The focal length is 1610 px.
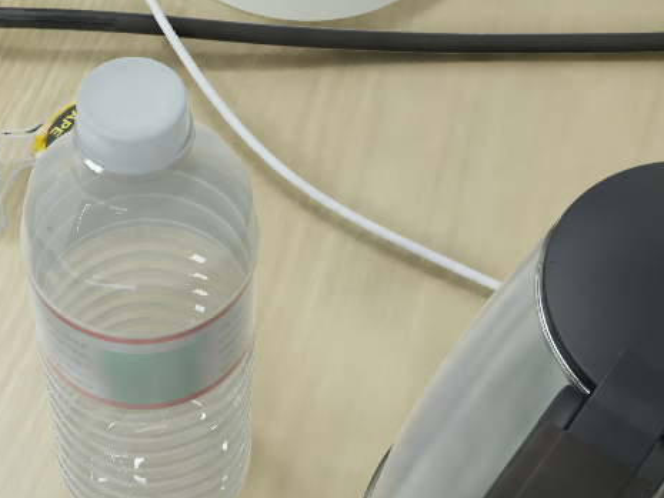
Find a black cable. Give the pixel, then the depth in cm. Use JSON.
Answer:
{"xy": [339, 40], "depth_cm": 64.8}

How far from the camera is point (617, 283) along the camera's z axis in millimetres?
370

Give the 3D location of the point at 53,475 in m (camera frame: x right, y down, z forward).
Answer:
(-0.094, 0.077, 0.543)

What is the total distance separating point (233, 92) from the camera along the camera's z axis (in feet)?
2.12

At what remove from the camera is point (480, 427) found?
0.40 meters

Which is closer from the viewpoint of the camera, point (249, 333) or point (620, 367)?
point (620, 367)

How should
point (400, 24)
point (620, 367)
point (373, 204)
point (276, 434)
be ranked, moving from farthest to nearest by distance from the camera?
point (400, 24), point (373, 204), point (276, 434), point (620, 367)

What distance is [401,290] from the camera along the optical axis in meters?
0.59

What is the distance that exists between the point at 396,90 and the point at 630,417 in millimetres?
315

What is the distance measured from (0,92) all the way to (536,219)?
217 mm

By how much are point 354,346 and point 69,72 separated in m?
0.17

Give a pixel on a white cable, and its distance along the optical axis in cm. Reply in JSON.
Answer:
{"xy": [370, 227], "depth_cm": 59.8}

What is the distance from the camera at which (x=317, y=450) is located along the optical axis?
55.4cm

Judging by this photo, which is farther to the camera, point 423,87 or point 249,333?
point 423,87

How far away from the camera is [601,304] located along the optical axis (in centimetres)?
36.8

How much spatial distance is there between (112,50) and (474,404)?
0.30 m

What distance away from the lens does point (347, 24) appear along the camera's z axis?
66.9 cm

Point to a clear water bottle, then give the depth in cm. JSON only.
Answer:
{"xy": [129, 358], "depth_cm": 42.7}

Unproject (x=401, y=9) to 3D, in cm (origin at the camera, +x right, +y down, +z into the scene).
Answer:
(2.9, -10.0, 67.6)

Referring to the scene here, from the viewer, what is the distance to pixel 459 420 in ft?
1.35
